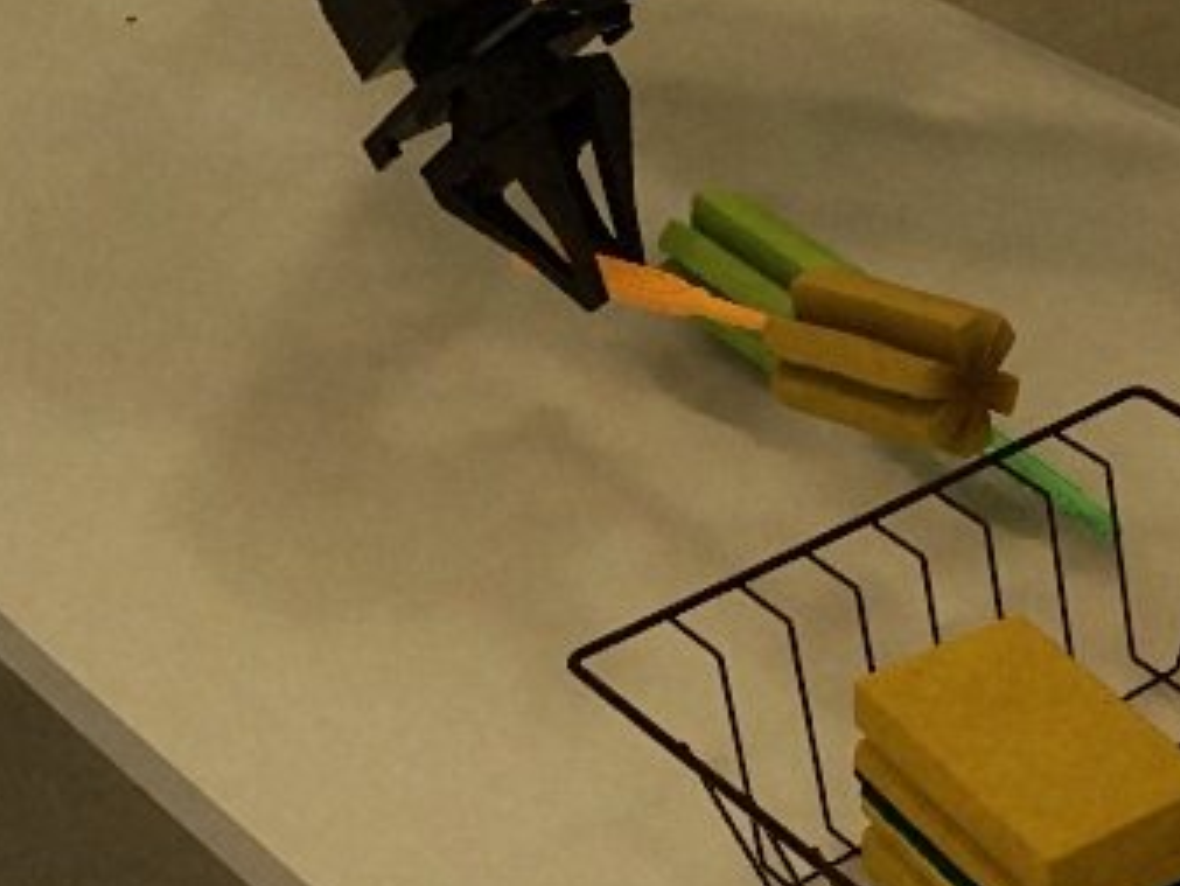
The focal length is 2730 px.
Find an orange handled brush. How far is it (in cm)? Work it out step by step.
Location: (884, 390)
Endpoints: (784, 406), (824, 266)
Size in pixels = √((824 − 784)² + (406 − 266)²) = 146 px
Real size ≈ 5.2 cm
Depth = focal length × real size / size in pixels = 2730 × 5.2 / 146 = 97.2 cm
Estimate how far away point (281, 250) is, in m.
1.231
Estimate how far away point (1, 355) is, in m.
1.171
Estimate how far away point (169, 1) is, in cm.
143.6
